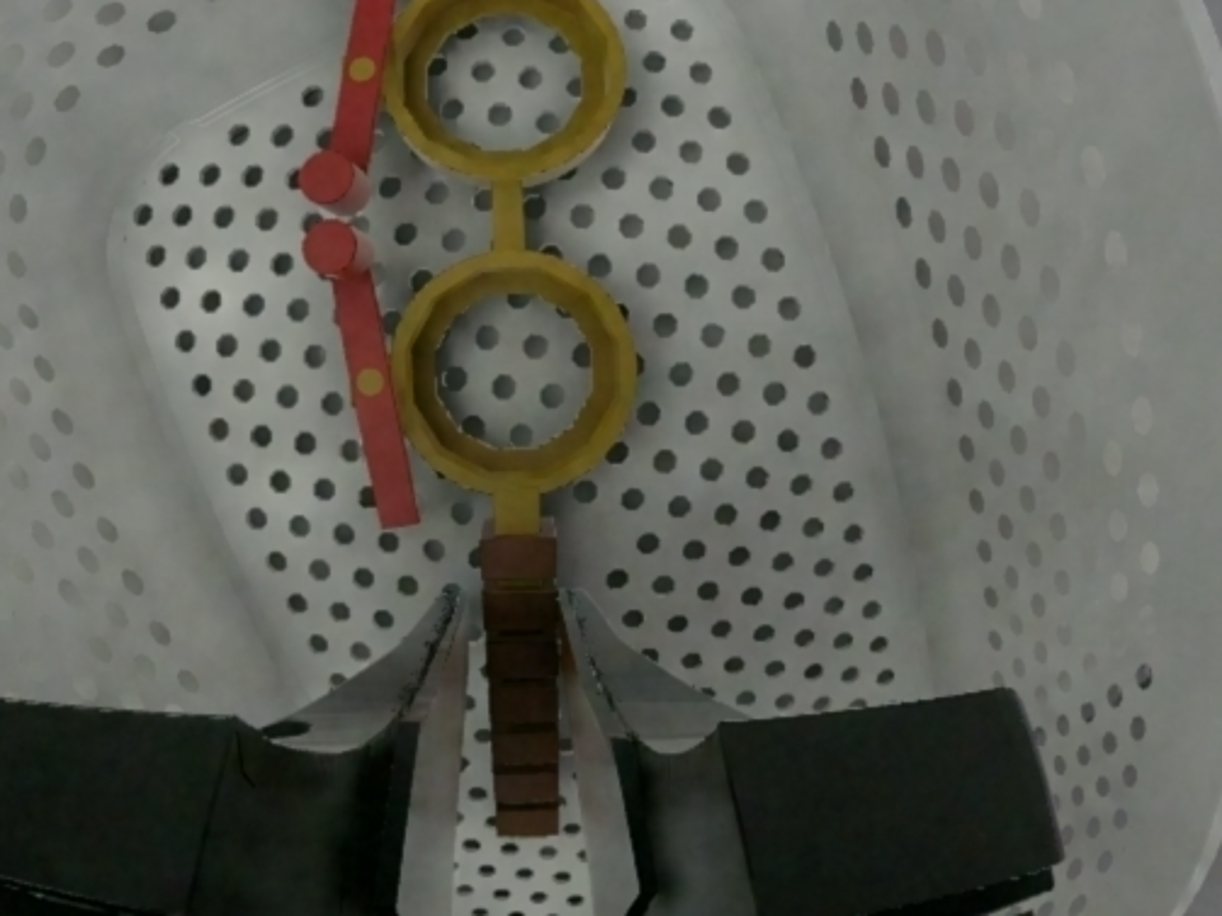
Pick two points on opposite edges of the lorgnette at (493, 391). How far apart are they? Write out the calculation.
Real span: about 5.5 cm
Edges: (350, 396), (635, 387)
Apparent span = sqrt((635 - 350)^2 + (396 - 387)^2) = 285 px
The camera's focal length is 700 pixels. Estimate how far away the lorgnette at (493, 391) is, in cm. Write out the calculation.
Distance = focal length * real span / apparent span = 700 * 5.5 / 285 = 13.5 cm
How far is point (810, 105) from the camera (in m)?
0.127
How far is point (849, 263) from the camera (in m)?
0.140
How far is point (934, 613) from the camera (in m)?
0.161
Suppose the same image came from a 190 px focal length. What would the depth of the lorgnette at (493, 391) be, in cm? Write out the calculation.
Distance = focal length * real span / apparent span = 190 * 5.5 / 285 = 3.7 cm
